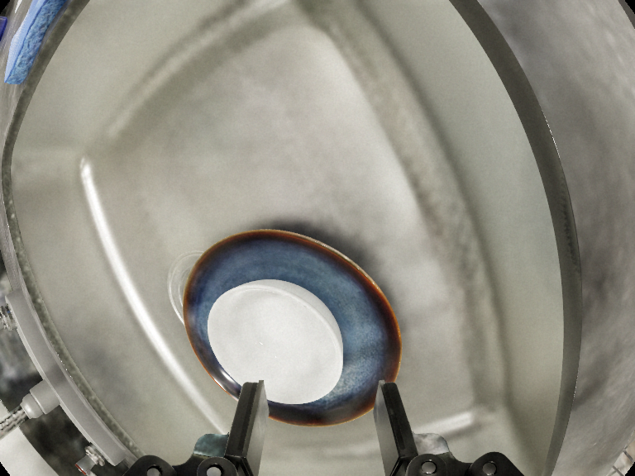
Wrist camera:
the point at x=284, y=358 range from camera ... 24.7 cm
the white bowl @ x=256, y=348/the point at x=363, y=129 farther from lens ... The white bowl @ x=256, y=348
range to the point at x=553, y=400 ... 8.9 cm
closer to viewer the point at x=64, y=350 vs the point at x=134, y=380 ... The point at x=64, y=350
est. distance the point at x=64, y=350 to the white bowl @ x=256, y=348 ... 22.4 cm
